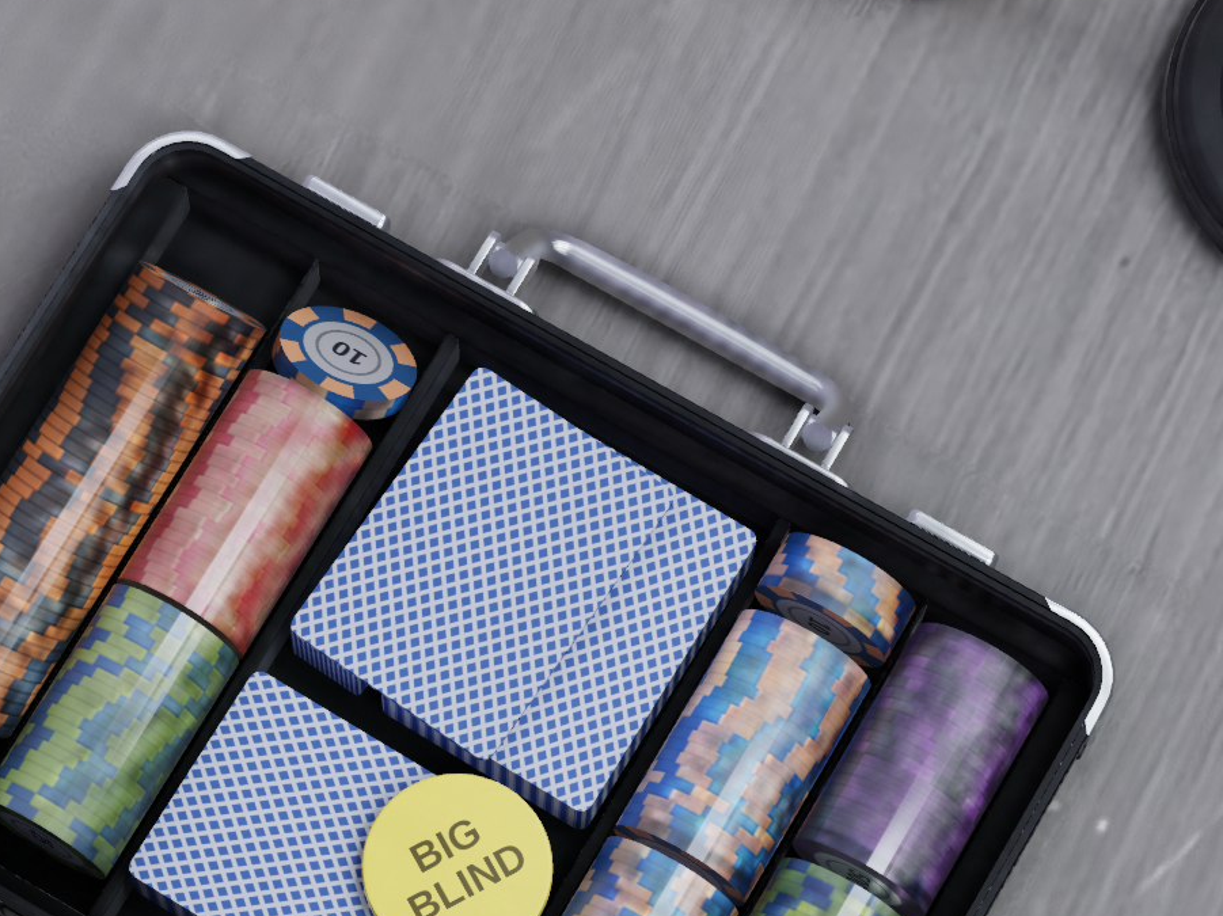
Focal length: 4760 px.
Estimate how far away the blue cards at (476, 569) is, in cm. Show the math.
Actual size ≈ 8.9 cm
Edges: (386, 697), (578, 427)
Apparent size = √((578 − 386)² + (697 − 427)²) = 331 px
Depth = focal length × actual size ÷ apparent size = 4760 × 8.9 ÷ 331 = 128.0 cm
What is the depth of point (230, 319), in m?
1.266
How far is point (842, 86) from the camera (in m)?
1.323
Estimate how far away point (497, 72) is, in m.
1.327
